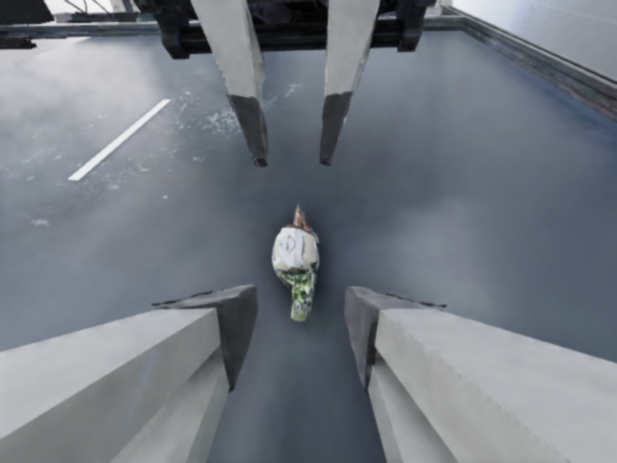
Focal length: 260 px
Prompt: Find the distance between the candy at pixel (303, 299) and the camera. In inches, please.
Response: 3.9 inches

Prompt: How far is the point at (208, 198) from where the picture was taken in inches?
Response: 6.5 inches

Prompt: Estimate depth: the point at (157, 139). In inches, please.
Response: 8.7 inches

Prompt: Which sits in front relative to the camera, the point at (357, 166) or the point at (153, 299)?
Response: The point at (153, 299)

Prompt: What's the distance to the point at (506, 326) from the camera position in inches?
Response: 4.1 inches

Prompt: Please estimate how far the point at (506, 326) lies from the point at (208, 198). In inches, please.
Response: 6.5 inches

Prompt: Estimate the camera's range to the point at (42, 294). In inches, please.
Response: 4.7 inches

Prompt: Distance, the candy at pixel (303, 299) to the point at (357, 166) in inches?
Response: 4.6 inches

